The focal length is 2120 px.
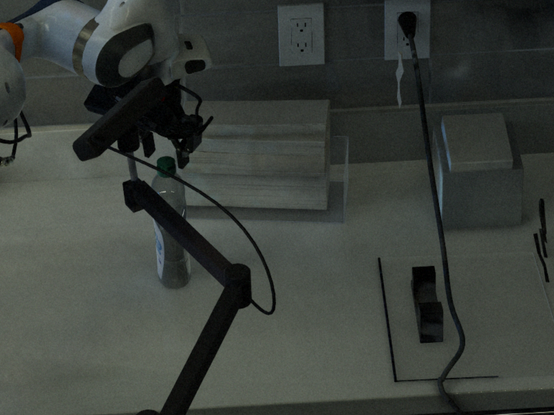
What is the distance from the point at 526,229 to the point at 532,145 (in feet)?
0.687

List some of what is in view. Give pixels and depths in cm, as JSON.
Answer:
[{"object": "gray box", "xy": [488, 163], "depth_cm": 337.5}, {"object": "black stand", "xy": [430, 313], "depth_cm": 319.4}, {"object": "folded paper towel", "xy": [235, 112], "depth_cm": 342.7}]

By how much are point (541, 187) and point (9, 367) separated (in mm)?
947

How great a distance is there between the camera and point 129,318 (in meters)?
3.298

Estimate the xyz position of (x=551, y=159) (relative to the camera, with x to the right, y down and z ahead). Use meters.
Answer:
(0.465, -0.082, 3.595)

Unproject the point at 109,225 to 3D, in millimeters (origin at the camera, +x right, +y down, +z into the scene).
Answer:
(-276, 30, 3486)

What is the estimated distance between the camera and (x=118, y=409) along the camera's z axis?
3135 millimetres

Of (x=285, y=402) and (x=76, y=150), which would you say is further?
(x=285, y=402)

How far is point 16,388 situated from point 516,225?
863 millimetres

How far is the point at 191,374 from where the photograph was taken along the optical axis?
8.279 feet

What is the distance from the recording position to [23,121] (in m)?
2.913

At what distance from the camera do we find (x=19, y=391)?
317.1 centimetres

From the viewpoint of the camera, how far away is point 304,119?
3405mm

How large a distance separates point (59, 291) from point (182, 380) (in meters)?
0.873

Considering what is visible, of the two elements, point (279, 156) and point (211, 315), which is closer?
point (211, 315)

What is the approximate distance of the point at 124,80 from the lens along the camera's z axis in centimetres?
298.8

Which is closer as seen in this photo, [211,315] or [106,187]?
[211,315]

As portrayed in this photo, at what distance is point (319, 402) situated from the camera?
10.293 feet
